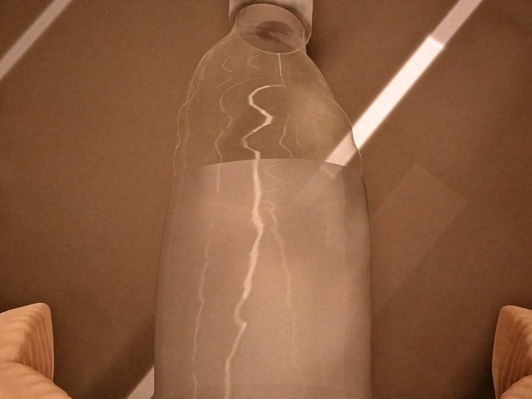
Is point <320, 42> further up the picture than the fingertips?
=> yes
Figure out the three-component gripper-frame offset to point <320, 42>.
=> right: 20 millimeters; up: 88 millimeters; forward: 75 millimeters
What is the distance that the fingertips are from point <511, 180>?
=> 103 millimeters
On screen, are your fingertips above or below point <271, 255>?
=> below
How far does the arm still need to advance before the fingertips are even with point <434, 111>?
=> 56 millimeters
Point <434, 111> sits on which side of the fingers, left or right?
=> right
